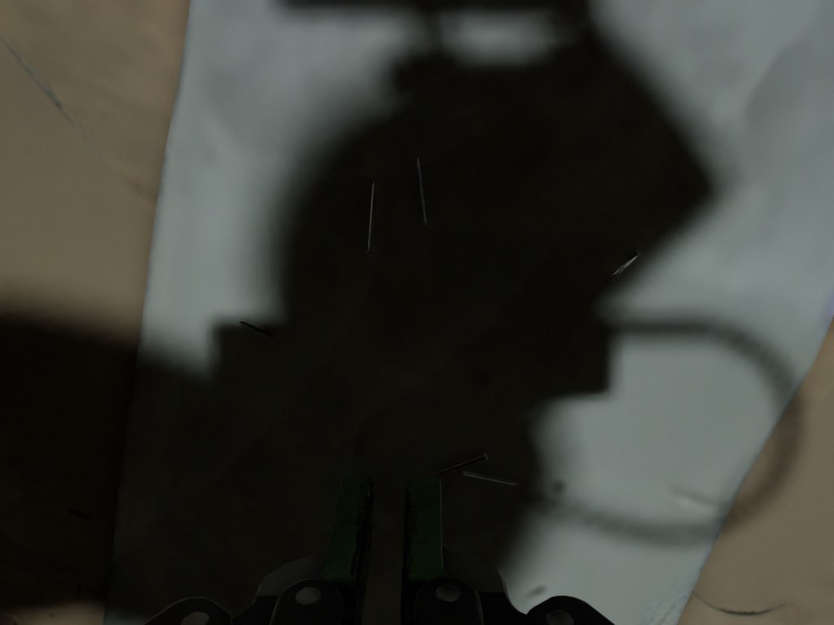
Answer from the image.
the point at 216,227 forward separation from the jaw tips along the tool axis (m):
0.072
fingertip-to-point at 444,6 distance (m):
0.155
the point at 216,227 lateral offset from jaws (m; positive means left):
0.063
finger alignment to the point at 695,35 (m; count left and up as positive):
(-0.096, 0.128)
the point at 695,35 offset from the jaw tips along pointing direction (m):
0.070
